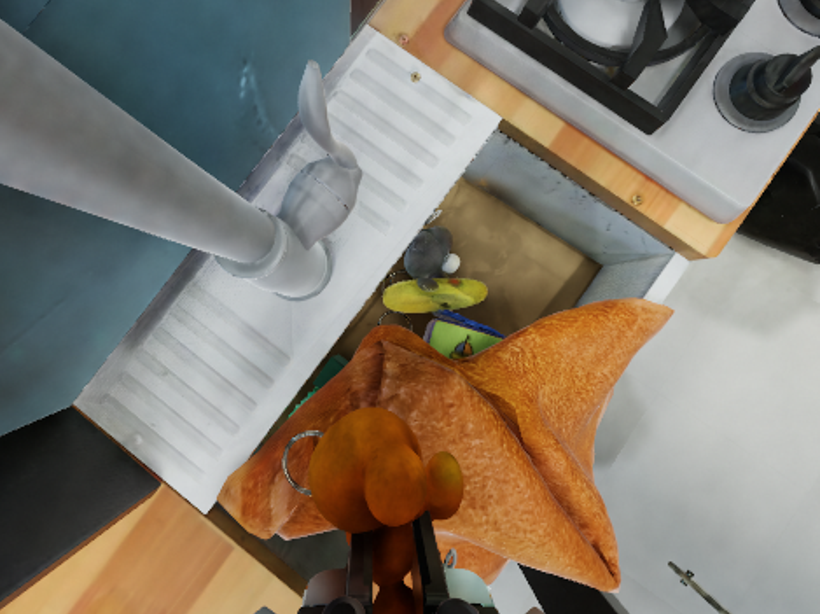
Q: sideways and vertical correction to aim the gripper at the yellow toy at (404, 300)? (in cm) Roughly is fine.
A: Right 2 centimeters and up 8 centimeters.
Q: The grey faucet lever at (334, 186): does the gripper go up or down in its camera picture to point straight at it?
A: Up.
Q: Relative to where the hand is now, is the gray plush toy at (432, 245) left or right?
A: Right.
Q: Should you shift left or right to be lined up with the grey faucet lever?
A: Left.
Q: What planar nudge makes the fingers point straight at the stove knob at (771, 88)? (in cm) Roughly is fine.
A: Right 22 centimeters and up 20 centimeters.
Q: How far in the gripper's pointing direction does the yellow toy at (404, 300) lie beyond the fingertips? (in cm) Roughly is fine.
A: 13 centimeters.
